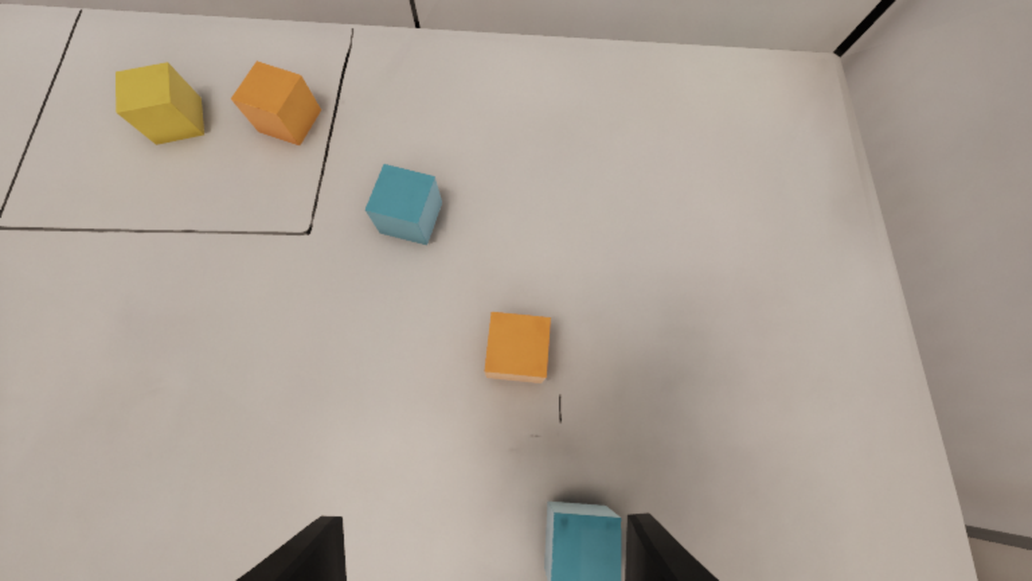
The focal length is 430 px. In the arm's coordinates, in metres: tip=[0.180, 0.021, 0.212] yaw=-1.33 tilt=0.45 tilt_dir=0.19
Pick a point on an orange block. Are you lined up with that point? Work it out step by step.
Orange block: at (507, 354)
Where the gripper would land: (497, 467)
Offset right in the picture ~ 0.005 m
Offset up in the picture ~ 0.072 m
Picture right, in the arm's axes = (cos(yaw), sin(yaw)) = (cos(-1.33), sin(-1.33)) = (0.238, -0.971)
Picture up, in the arm's axes = (-sin(yaw), cos(yaw)) = (0.971, 0.238)
Move = offset right * picture right + offset up * picture up = 0.005 * (0.238, -0.971) + 0.072 * (0.971, 0.238) = (0.071, 0.012) m
Target = tip + move = (0.180, 0.021) + (0.071, 0.012) = (0.251, 0.033) m
Distance to move = sqrt(0.071**2 + 0.012**2) = 0.072 m
Lined up (within 0.02 m)? 0.072 >= 0.02, so no
